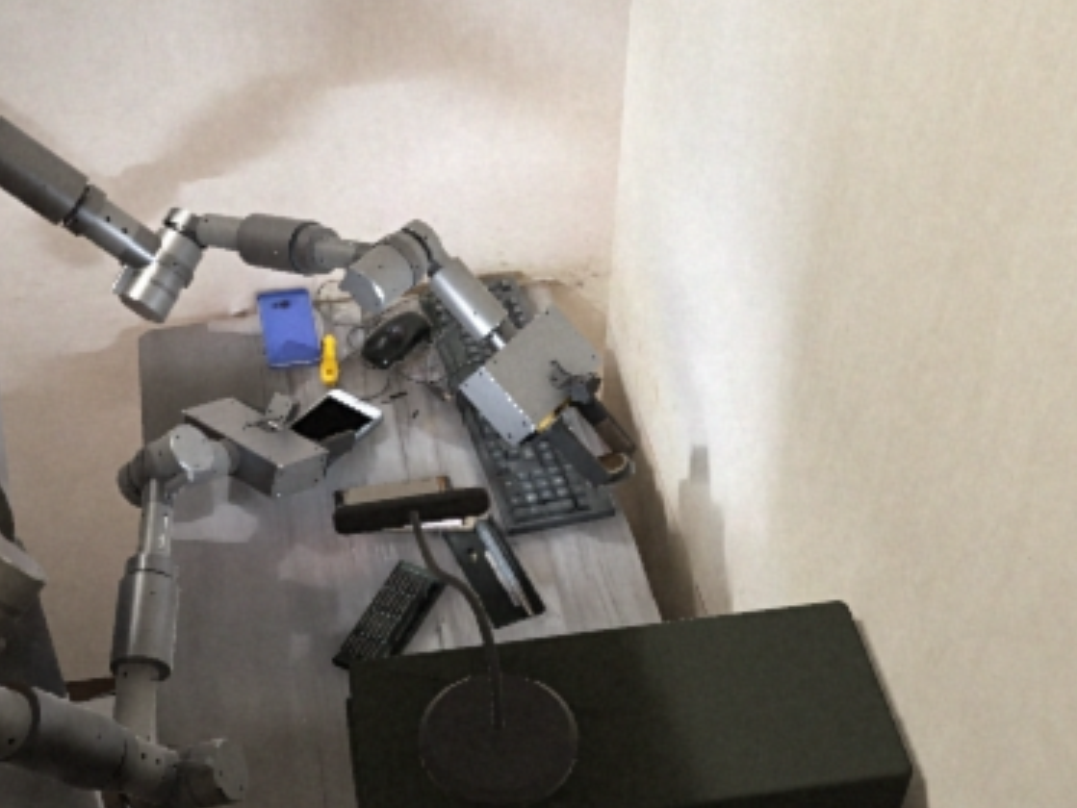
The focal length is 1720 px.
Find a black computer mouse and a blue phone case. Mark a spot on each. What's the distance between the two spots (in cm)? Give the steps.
Black computer mouse: pixel (399, 333), depth ≈ 215.2 cm
Blue phone case: pixel (284, 333), depth ≈ 220.0 cm
Gap in the image plane ≈ 15.1 cm
Depth gap = 220.0 − 215.2 = 4.8 cm
Straight-line distance = √(gap in the image plane² + depth gap²) = √(15.1² + 4.8²) = 15.8 cm
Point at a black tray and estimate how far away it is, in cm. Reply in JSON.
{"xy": [498, 601], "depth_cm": 190.5}
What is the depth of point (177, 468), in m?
1.737
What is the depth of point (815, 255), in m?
1.468
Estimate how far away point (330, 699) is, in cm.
181.5
